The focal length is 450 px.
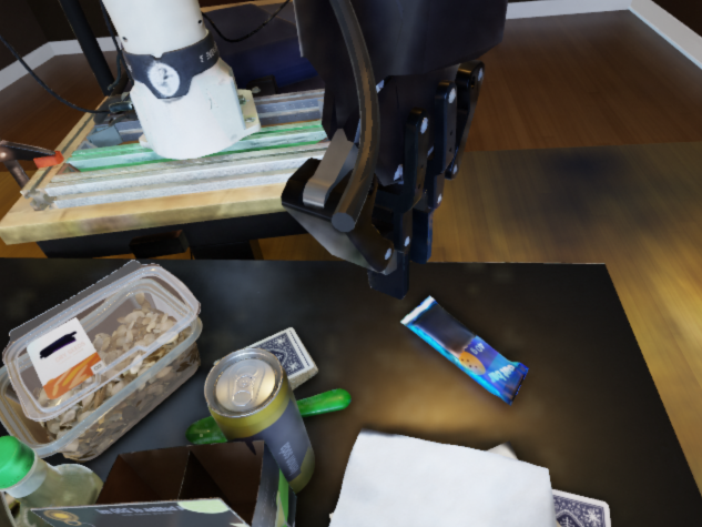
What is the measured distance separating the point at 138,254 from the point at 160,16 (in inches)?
12.94

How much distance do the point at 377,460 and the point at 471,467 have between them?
81mm

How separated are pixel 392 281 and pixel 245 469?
20.7 cm

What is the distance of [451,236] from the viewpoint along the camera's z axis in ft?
5.701

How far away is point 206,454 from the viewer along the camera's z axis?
0.323m

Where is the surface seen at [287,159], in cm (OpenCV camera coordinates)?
(-9.1, -15.0, 65.0)

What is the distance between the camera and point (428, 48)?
0.137 metres

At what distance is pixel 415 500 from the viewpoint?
0.370 meters

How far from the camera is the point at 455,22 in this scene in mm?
136

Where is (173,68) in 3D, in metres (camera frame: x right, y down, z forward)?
(-0.226, -0.249, 0.575)

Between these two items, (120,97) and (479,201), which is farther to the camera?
(479,201)

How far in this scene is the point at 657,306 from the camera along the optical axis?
140.7cm

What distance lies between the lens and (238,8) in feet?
3.598

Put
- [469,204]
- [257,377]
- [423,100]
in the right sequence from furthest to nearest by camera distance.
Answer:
[469,204] > [257,377] > [423,100]

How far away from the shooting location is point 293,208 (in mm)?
159

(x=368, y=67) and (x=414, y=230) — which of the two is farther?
(x=414, y=230)

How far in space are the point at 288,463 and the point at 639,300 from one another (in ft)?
4.753

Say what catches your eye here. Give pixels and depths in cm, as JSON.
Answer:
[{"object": "blue snack packet", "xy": [451, 331], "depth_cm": 48.3}, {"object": "drink can", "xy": [253, 402], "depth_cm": 30.1}, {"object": "green spoon", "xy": [308, 408], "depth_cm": 44.1}]
